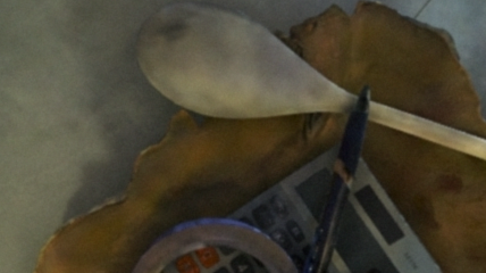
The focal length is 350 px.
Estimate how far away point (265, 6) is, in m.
0.253
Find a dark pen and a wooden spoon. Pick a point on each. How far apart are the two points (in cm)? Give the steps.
Dark pen: pixel (320, 261), depth ~ 19.1 cm
Wooden spoon: pixel (193, 56), depth ~ 19.2 cm
Difference in the image plane ~ 13.3 cm
Depth difference = 19.2 - 19.1 = 0.1 cm
Distance = sqrt(difference in the image plane**2 + depth difference**2) = sqrt(13.3**2 + 0.1**2) = 13.3 cm
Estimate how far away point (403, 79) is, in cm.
22.7
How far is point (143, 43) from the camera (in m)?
0.187
